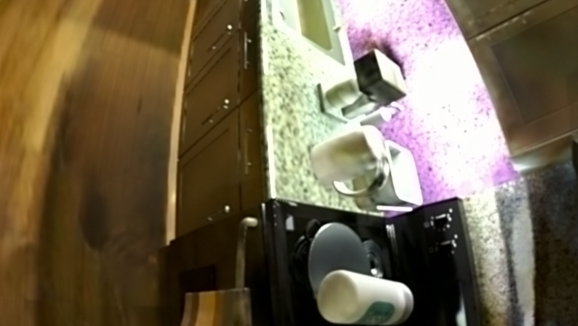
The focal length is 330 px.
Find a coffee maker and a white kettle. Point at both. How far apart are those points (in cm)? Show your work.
Coffee maker: at (381, 87), depth ≈ 107.4 cm
White kettle: at (335, 152), depth ≈ 101.2 cm
Gap across the image ≈ 29.1 cm
Depth gap = 107.4 - 101.2 = 6.2 cm
Straight-line distance = √(gap across the image² + depth gap²) = √(29.1² + 6.2²) = 29.8 cm
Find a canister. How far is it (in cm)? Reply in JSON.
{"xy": [391, 306], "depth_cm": 75.6}
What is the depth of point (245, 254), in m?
0.865
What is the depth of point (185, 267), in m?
1.100
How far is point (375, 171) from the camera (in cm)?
113.7
